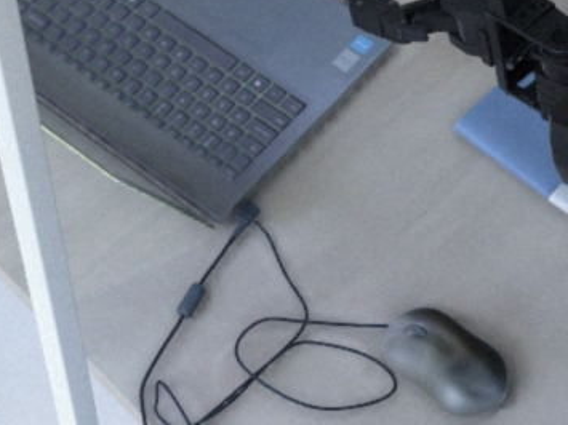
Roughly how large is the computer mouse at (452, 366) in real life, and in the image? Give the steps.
Physical span ≈ 11.5 cm
Edge pixels: (393, 319), (498, 402)
Apparent span = sqrt((498 - 393)^2 + (402 - 319)^2) = 134 px
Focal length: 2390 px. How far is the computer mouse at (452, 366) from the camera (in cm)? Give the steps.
Depth = focal length * physical span / apparent span = 2390 * 11.5 / 134 = 205.1 cm
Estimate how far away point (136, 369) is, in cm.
203.7
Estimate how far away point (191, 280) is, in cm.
207.9
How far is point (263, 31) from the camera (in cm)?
219.5
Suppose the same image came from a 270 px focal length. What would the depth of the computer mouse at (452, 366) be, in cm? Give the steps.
Depth = focal length * physical span / apparent span = 270 * 11.5 / 134 = 23.2 cm
